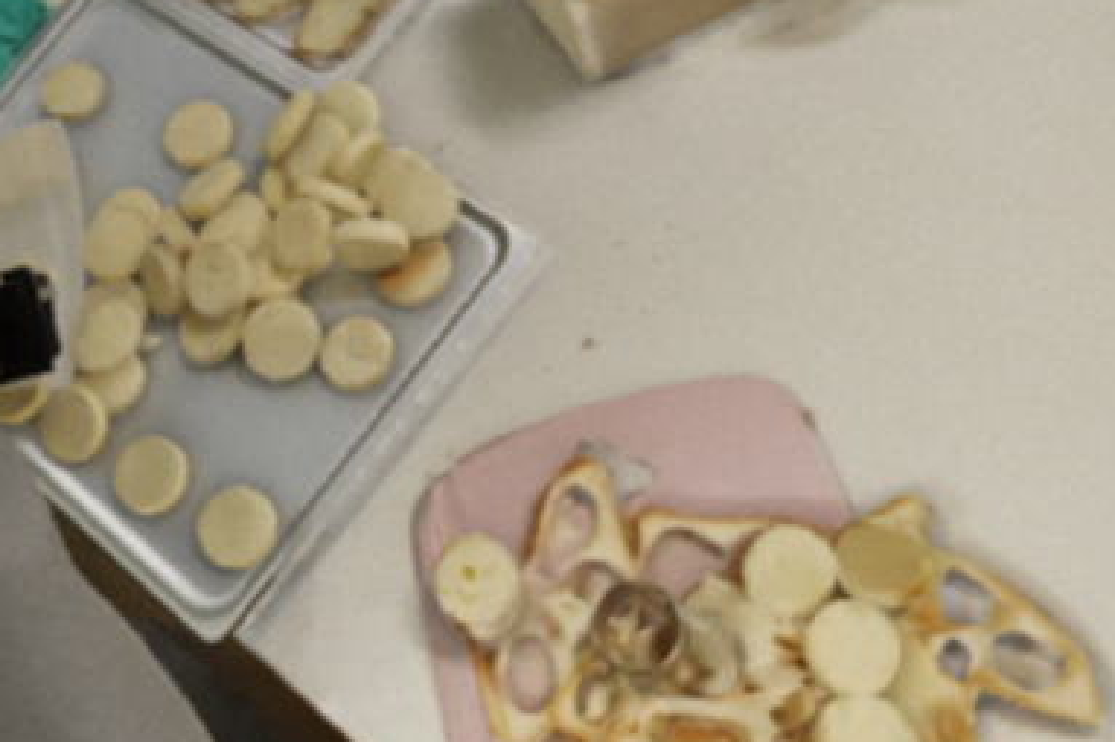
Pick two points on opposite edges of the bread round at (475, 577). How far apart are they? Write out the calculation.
True size ≈ 5.4 cm
Edges: (475, 535), (475, 625)
Size in pixels = 625 - 535 = 90 px
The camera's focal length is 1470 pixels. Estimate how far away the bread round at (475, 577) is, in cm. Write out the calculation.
Distance = focal length · true size / size in pixels = 1470 · 5.4 / 90 = 88.2 cm
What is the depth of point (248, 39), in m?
1.114
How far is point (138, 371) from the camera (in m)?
1.038
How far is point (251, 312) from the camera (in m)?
1.021
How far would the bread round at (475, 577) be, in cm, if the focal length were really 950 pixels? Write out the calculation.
Distance = focal length · true size / size in pixels = 950 · 5.4 / 90 = 57.0 cm
